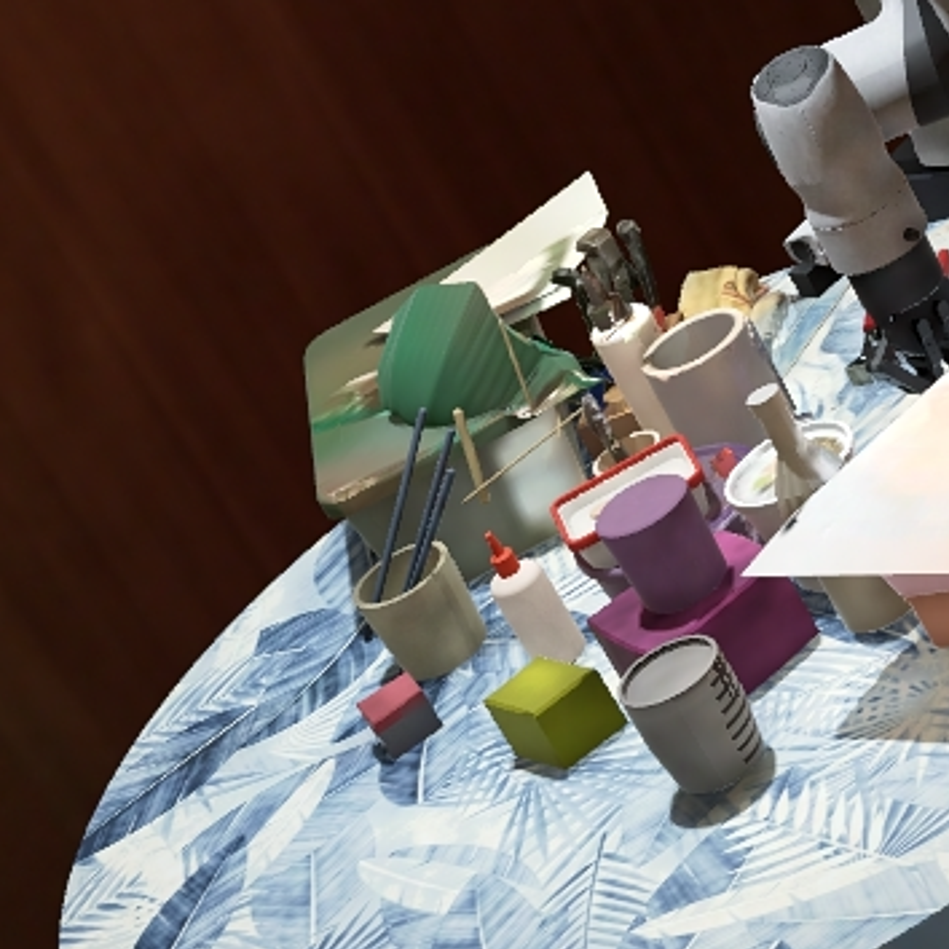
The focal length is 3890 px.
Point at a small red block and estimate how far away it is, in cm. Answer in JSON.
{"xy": [387, 711], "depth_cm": 335.0}
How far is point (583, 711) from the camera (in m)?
3.190
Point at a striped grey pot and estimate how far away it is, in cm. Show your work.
Pixel: (679, 695)
Edges: (654, 649), (732, 782)
Span in the image = √((732 − 654)² + (782 − 649)²) = 154 px
Real span ≈ 12.4 cm
Depth = focal length × real span ÷ span in the image = 3890 × 12.4 ÷ 154 = 313.2 cm
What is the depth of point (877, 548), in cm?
293.5
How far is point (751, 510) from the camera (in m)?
3.172
